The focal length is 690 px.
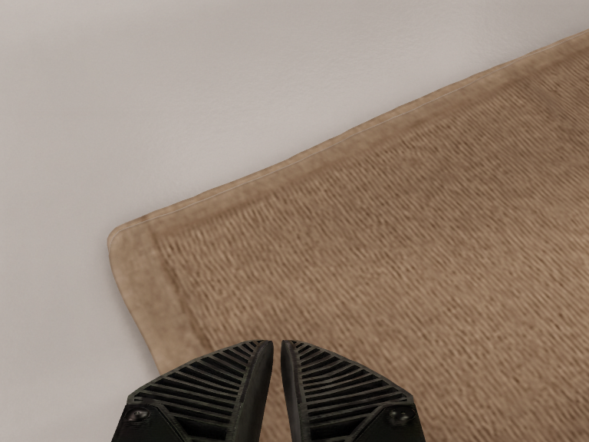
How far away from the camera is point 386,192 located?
26.9 cm

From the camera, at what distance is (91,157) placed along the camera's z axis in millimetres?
285

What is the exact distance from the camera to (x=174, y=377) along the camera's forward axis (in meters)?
0.169

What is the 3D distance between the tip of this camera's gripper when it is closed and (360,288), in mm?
56

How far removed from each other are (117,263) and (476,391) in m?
0.132

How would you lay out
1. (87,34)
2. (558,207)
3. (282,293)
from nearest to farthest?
(282,293)
(558,207)
(87,34)

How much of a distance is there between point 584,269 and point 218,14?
205mm

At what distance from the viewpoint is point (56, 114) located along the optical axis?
0.980 ft

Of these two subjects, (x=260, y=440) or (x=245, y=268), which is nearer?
(x=260, y=440)

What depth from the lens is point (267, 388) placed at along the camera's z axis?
7.54 inches

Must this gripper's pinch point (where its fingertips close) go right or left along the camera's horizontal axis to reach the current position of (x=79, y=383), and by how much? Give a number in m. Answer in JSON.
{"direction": "left", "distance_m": 0.066}

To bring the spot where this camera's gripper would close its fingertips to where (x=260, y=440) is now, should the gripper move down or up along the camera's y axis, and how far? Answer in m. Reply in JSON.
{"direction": "down", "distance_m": 0.027}

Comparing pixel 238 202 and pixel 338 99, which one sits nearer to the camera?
pixel 238 202

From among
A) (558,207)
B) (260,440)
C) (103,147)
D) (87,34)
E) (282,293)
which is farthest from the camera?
(87,34)

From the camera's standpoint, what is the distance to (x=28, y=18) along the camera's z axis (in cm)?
33.6

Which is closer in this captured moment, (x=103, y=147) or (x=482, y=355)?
(x=482, y=355)

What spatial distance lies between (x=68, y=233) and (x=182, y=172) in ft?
0.166

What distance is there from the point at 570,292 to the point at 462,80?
0.110 meters

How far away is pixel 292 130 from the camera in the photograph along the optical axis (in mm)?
294

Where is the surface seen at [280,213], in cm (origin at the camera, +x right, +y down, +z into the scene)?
(-0.5, -0.3, 26.3)

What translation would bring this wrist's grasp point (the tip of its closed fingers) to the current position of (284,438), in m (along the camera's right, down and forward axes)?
(0.002, 0.027, 0.013)

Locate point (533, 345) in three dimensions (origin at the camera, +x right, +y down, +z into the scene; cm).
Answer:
(8.0, 4.2, 23.3)

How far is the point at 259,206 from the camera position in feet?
0.870

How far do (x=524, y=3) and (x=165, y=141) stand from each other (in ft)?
0.633

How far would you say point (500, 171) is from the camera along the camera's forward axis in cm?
27.6

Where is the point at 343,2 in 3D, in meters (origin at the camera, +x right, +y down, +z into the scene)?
(0.024, -0.109, 0.344)

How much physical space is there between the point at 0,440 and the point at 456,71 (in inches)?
9.36
